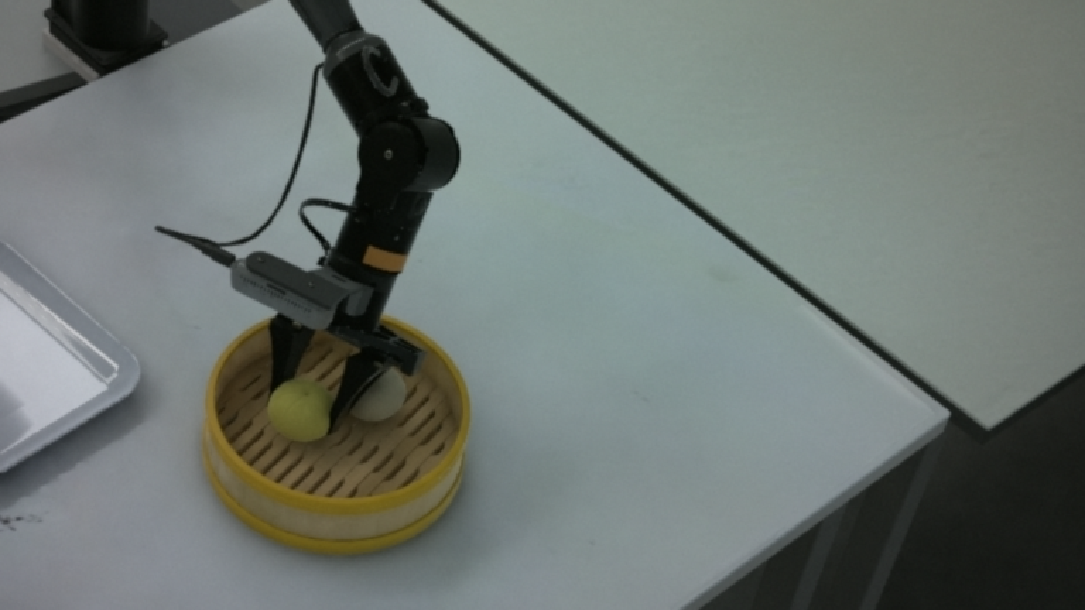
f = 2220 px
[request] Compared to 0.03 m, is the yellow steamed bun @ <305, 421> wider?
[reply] yes
